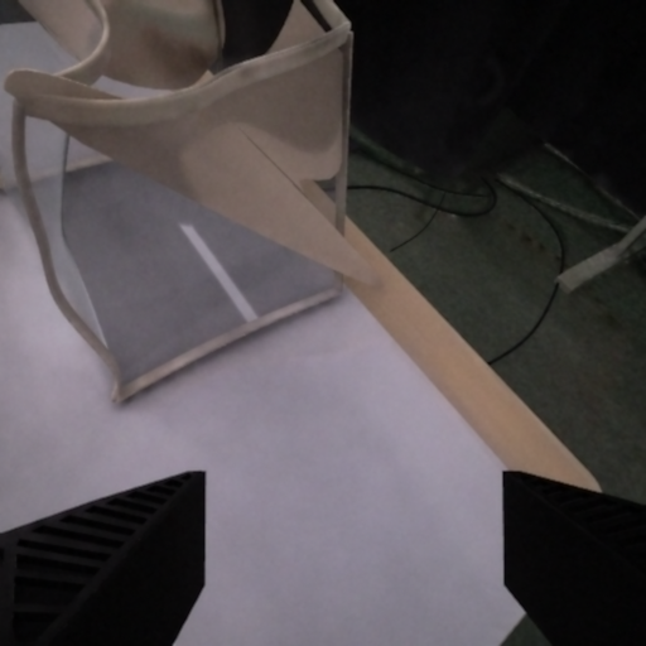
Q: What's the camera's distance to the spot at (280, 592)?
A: 0.287 meters
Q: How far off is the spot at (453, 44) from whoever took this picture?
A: 1.326 meters
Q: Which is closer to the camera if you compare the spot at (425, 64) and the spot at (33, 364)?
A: The spot at (33, 364)
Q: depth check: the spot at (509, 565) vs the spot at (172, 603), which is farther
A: The spot at (509, 565)
